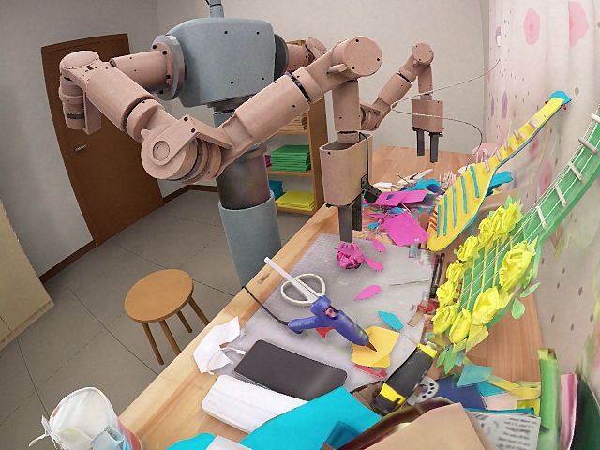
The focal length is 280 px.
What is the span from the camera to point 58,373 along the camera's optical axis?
1.052 meters

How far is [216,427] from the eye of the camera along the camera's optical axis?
309 mm

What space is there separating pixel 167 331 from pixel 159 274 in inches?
10.98

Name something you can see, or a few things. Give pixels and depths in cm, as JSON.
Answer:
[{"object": "green guitar", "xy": [466, 299], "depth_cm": 39.5}, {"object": "yellow teardrop-shaped craft", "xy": [446, 215], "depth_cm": 59.7}, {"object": "blue hot glue gun", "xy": [335, 321], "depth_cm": 38.8}, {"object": "pink foam sheet", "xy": [407, 232], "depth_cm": 68.9}]

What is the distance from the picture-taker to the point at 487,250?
1.326 feet

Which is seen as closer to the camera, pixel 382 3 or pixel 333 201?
pixel 333 201

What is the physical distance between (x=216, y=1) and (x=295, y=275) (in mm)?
734

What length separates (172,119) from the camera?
0.350 meters

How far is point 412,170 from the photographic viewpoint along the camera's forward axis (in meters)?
1.110

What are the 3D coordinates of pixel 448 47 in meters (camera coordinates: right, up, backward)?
(1.031, 1.232, -1.483)

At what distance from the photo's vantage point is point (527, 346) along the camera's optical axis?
0.335 meters

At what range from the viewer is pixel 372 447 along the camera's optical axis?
16.3 cm

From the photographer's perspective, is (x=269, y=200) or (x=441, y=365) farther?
(x=269, y=200)

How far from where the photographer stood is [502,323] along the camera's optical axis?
0.391 m

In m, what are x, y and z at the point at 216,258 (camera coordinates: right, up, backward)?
(-0.625, -0.248, -2.018)

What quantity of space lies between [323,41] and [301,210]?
1.422 m

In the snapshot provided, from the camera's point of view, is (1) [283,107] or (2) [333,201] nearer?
(1) [283,107]

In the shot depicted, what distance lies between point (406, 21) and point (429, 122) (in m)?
1.439
